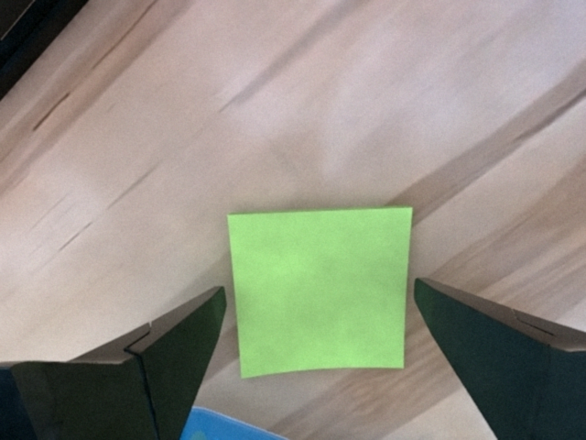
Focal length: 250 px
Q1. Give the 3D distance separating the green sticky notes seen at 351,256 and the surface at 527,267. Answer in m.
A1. 0.084 m

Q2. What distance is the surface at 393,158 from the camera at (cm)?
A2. 10.2 cm

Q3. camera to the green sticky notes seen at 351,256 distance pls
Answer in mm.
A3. 106 mm

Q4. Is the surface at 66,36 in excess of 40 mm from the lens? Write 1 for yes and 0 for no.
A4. 1

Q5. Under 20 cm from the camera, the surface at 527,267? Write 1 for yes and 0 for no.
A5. 1

